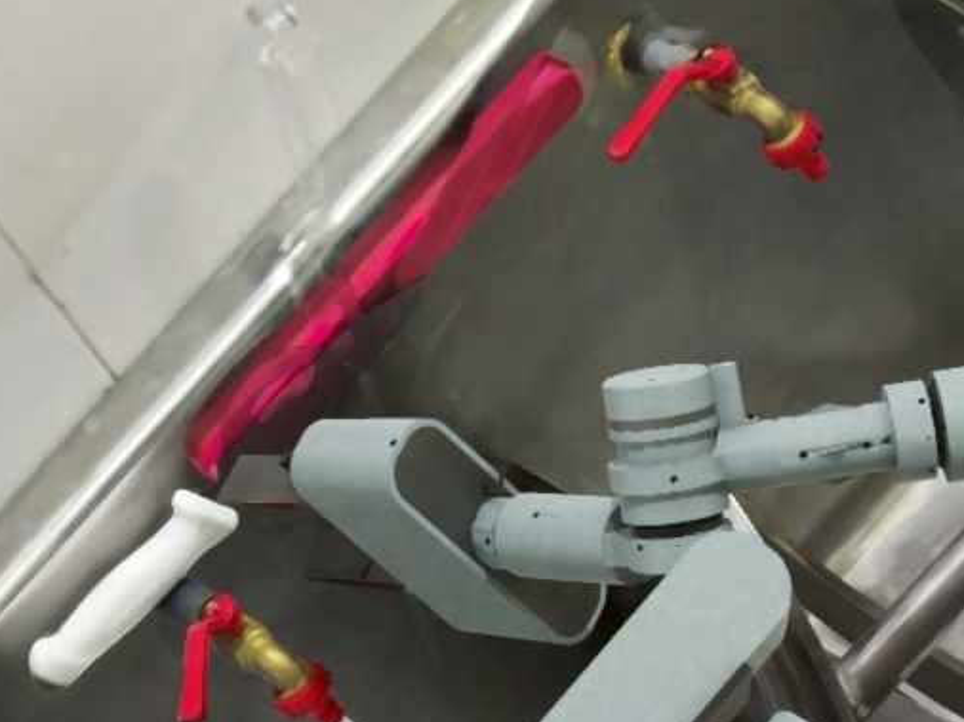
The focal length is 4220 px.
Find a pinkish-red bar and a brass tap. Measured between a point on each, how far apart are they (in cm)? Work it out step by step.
Pinkish-red bar: at (475, 189), depth ≈ 234.5 cm
Brass tap: at (694, 73), depth ≈ 230.1 cm
Difference across the image ≈ 13.1 cm
Depth difference = 234.5 - 230.1 = 4.4 cm
Total distance = √(difference across the image² + depth difference²) = √(13.1² + 4.4²) = 13.8 cm
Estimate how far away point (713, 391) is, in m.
2.00
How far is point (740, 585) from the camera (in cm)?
153.7
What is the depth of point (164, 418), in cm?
230.0
